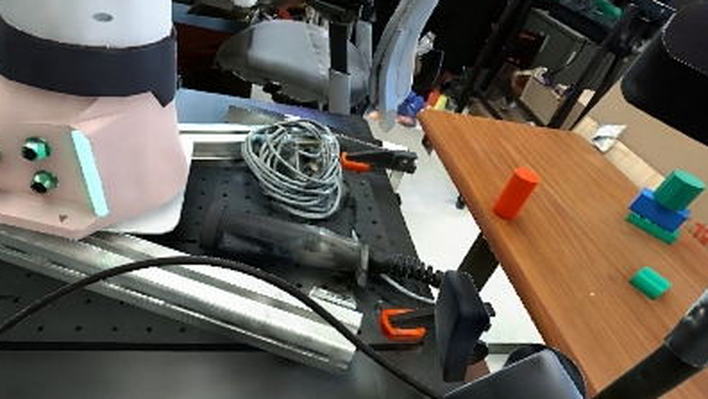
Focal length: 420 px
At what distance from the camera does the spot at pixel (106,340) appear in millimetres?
307 mm

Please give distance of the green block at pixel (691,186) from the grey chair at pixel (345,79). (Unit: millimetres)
772 mm

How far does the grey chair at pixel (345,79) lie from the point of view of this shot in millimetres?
1109 mm

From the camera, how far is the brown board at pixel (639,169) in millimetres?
747 mm

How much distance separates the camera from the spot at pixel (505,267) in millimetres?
483 mm

